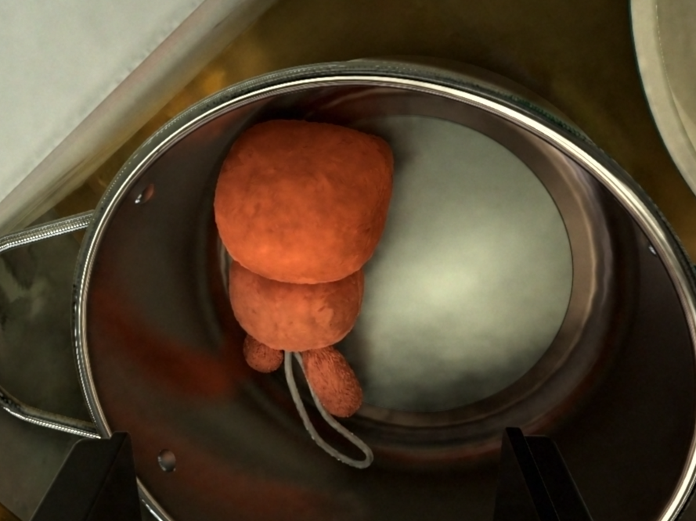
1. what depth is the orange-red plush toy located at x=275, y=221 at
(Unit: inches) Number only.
5.6
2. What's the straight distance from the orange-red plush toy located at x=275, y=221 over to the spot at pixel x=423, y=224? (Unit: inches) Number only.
1.9
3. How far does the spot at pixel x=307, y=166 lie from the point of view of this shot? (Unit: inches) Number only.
5.7
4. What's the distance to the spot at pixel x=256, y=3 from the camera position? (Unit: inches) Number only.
5.5
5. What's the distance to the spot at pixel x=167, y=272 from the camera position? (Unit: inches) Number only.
6.8
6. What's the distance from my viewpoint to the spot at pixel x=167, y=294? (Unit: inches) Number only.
6.8
